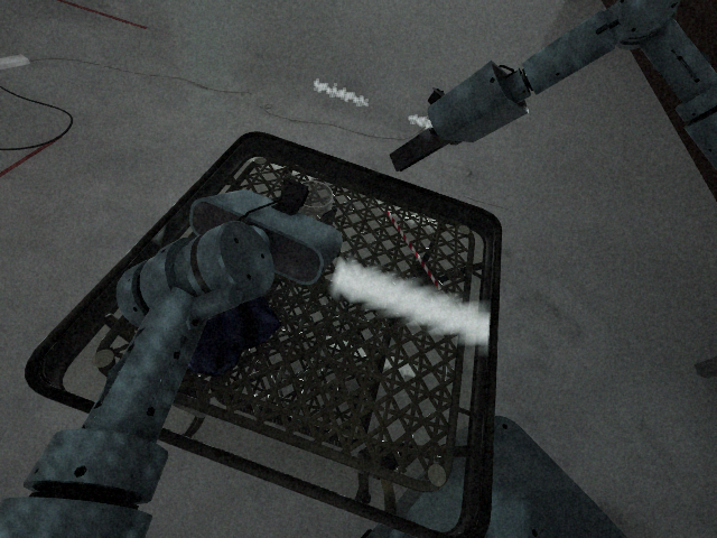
Query: Camera-to-spot at pixel 85,435 range? [centimeters]
Result: ~13.3 cm
Query: Is the spot at pixel 510,441 in front of the spot at pixel 464,124, as seen from the camera? Reply YES or NO.
Result: NO
Query: quick check: the spot at pixel 404,158 or the spot at pixel 525,499 closer to cam?
Result: The spot at pixel 404,158
Query: Where along the depth axis is the spot at pixel 492,528, counting from the camera? [centimeters]
Result: ~67.2 cm
Query: Are the camera and the spot at pixel 351,499 less than 80 cm apart? Reply YES or NO.
Result: YES
